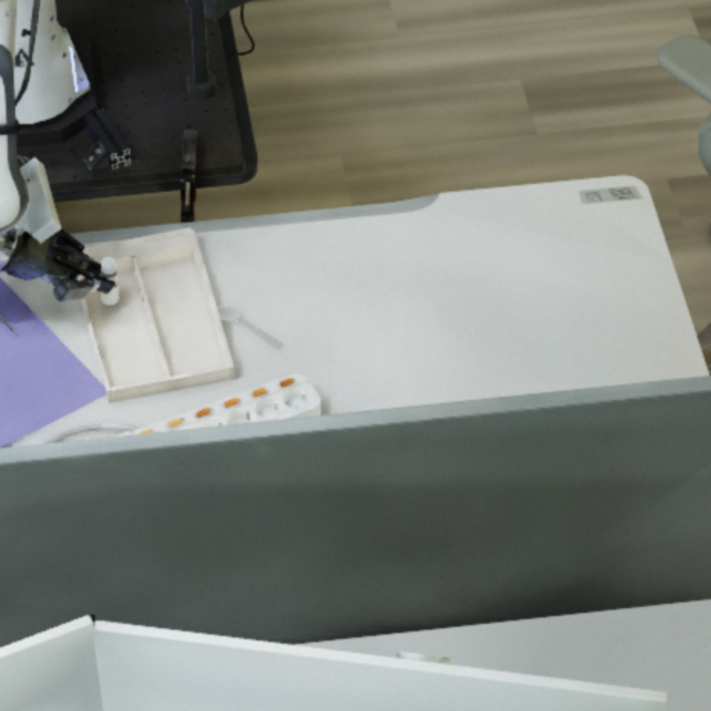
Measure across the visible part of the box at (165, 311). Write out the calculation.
Physical size ≈ 18.3 cm
Edge pixels: (89, 332), (214, 299)
Size in the image = √((214 − 89)² + (332 − 299)²) = 129 px
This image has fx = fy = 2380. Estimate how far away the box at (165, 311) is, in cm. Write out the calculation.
Depth = focal length × physical size / size in the image = 2380 × 18.3 / 129 = 337.6 cm
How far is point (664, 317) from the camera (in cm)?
333.2
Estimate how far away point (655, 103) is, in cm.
473.2
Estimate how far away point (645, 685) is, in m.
2.907
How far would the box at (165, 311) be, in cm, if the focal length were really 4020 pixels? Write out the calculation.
Depth = focal length × physical size / size in the image = 4020 × 18.3 / 129 = 570.3 cm
